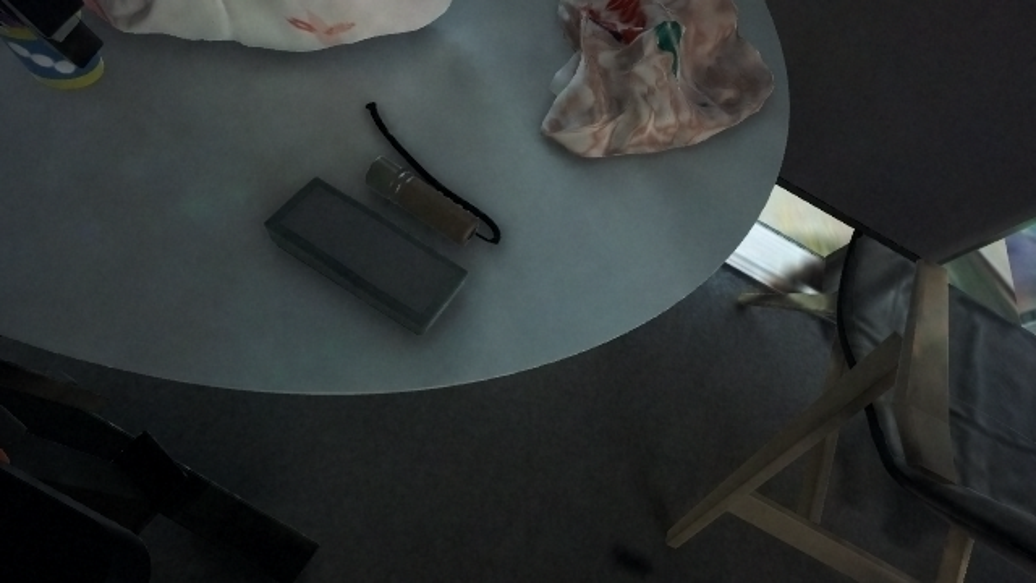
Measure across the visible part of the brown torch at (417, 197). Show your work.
Actual size: about 9.0 cm
Endpoints: (370, 166), (474, 235)
Size in pixels = sqrt((474 - 370)^2 + (235 - 166)^2) = 125 px
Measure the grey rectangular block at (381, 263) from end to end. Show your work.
Actual size: about 12.6 cm
Endpoints: (285, 202), (447, 305)
Size in pixels = sqrt((447 - 285)^2 + (305 - 202)^2) = 192 px
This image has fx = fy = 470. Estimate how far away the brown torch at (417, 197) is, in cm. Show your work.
Distance = focal length * actual size / size in pixels = 470 * 9.0 / 125 = 33.8 cm
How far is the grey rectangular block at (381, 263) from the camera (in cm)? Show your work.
Distance = focal length * actual size / size in pixels = 470 * 12.6 / 192 = 30.8 cm
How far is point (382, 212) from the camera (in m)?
0.362
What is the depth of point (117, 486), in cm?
65.6
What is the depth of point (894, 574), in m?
0.955
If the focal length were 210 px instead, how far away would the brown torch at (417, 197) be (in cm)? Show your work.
Distance = focal length * actual size / size in pixels = 210 * 9.0 / 125 = 15.1 cm
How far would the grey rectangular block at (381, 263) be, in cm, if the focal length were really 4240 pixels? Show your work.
Distance = focal length * actual size / size in pixels = 4240 * 12.6 / 192 = 278.2 cm
